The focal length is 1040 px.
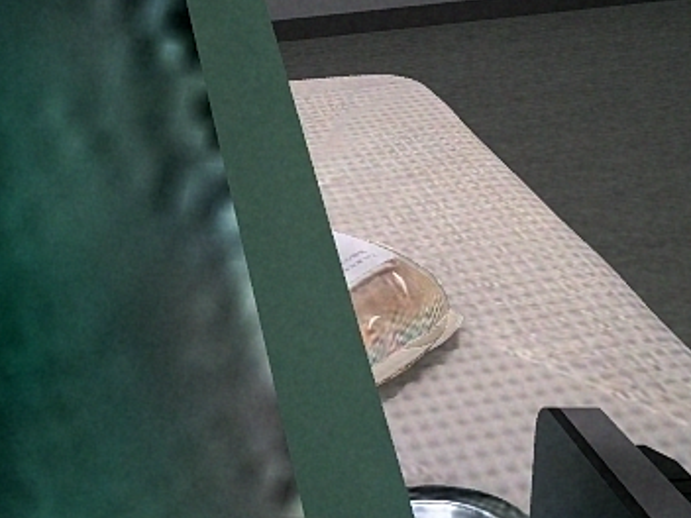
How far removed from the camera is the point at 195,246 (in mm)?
99

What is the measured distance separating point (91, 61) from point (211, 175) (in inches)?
0.59

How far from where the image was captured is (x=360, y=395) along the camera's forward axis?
4.81 inches

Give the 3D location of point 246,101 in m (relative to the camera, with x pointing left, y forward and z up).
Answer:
(0.010, 0.102, 0.015)

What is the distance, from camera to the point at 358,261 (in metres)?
0.47

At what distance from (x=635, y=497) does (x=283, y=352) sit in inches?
1.48

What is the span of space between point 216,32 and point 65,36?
1.4 cm

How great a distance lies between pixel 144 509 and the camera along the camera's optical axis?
103mm

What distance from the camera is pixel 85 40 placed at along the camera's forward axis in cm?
9.1

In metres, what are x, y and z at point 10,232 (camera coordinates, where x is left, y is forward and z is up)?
(0.031, 0.095, 0.003)

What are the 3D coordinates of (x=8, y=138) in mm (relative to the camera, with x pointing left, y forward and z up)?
(30, 93, 11)

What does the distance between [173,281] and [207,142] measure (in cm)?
1.4

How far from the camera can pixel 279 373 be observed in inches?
4.17

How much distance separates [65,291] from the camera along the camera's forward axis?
95 millimetres

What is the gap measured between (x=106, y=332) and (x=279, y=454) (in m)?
0.02

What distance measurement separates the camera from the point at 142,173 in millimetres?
95

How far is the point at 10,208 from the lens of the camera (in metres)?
0.10
